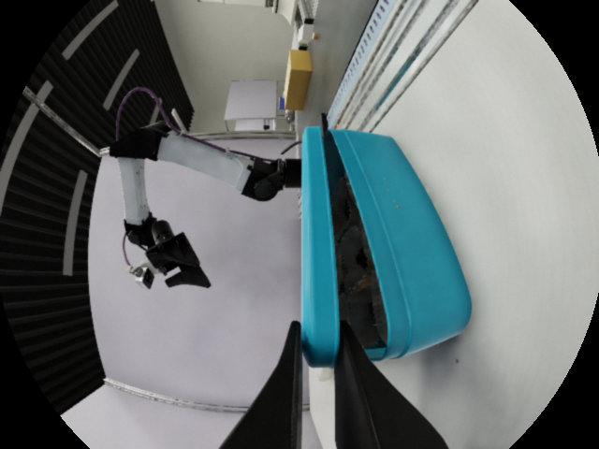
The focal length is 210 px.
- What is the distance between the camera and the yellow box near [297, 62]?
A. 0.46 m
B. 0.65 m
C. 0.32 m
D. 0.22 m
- A. 0.46 m
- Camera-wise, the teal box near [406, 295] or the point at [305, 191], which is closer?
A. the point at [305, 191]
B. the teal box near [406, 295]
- B. the teal box near [406, 295]
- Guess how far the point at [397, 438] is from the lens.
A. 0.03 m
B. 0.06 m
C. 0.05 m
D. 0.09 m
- A. 0.03 m
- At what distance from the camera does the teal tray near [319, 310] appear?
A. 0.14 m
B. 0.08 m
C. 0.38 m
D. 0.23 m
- B. 0.08 m
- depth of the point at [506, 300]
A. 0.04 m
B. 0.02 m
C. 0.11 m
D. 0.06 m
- D. 0.06 m
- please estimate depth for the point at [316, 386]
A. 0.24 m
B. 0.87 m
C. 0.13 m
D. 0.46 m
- D. 0.46 m
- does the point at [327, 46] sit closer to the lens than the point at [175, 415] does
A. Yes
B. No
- A. Yes
